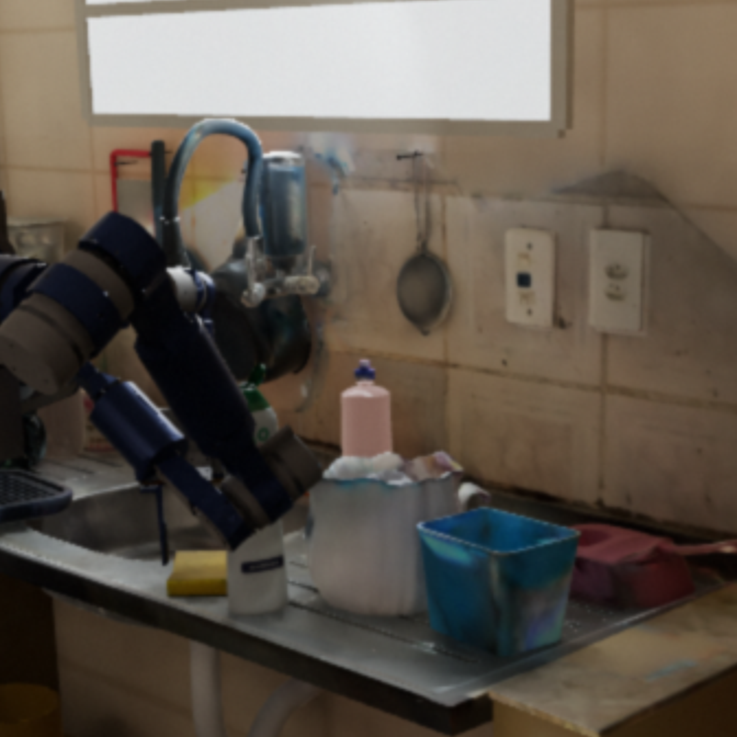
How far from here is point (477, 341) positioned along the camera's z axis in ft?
7.463

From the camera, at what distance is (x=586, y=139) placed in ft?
6.906

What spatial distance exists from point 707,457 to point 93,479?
94.8 cm

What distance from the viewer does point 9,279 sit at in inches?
59.73

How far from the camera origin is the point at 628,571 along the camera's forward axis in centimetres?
193.6

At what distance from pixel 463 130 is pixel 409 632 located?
0.675 meters

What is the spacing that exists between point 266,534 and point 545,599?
1.060 feet

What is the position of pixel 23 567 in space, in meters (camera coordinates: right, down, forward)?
(-0.432, 0.247, 2.157)

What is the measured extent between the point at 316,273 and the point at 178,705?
847 mm

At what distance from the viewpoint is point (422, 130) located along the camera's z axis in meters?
2.273

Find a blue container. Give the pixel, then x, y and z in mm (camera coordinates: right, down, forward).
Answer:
[520,573], at (154, 207, 1767)

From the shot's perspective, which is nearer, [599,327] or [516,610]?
[516,610]

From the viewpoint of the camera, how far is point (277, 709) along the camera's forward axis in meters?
2.510

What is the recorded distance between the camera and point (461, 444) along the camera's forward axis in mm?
2321

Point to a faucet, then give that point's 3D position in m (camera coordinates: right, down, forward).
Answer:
[172, 242], at (-0.247, -0.157, 2.212)

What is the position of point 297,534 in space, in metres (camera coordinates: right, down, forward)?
(-0.092, 0.214, 2.251)

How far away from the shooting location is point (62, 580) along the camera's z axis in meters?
2.097

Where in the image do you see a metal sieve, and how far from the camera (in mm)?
[433, 305], 2299 mm
